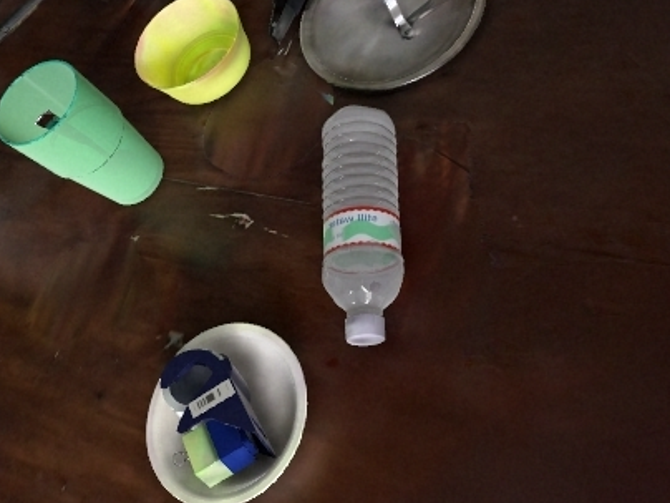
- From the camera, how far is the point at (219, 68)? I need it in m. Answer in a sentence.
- It's roughly 0.676 metres from the lens.
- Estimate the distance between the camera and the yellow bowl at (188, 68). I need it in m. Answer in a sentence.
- It's about 0.749 metres away.
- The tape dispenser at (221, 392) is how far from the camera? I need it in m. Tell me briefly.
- About 0.523 metres.
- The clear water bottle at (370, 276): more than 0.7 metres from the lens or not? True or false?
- False.
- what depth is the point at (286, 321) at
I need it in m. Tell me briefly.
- Around 0.596 metres.
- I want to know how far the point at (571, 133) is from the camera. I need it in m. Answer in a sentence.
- I'd estimate 0.560 metres.
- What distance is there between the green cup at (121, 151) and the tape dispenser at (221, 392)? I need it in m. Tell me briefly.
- Around 0.255 metres, point to point.
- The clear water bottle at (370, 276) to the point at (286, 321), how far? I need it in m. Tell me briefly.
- approx 0.110 metres
